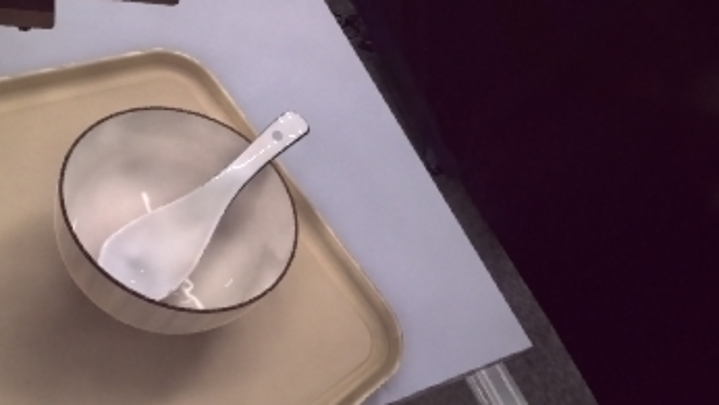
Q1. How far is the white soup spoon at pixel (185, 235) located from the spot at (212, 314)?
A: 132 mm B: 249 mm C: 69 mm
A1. C: 69 mm

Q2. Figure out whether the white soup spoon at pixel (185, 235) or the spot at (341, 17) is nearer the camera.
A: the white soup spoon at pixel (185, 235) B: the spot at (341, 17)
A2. A: the white soup spoon at pixel (185, 235)

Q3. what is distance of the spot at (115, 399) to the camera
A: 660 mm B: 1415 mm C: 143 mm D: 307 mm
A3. D: 307 mm

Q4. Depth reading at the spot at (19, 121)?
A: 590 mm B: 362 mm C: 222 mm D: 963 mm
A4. B: 362 mm

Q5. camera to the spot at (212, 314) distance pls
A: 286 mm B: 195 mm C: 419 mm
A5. A: 286 mm

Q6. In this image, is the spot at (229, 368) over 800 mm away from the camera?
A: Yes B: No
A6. B: No

